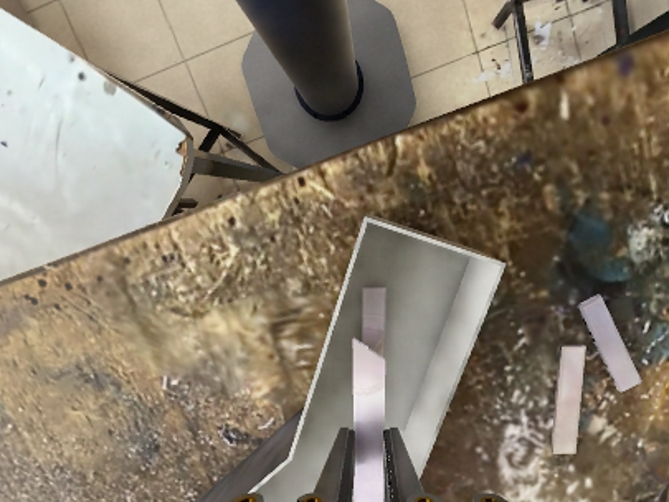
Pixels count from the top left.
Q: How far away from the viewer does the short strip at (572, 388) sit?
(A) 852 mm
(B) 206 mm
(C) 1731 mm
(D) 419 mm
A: (B)
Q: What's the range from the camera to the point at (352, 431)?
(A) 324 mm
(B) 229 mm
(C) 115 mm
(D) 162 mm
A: (D)
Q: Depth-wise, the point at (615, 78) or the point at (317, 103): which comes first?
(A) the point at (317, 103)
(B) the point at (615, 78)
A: (B)
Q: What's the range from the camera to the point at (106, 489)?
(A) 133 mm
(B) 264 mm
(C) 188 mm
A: (B)
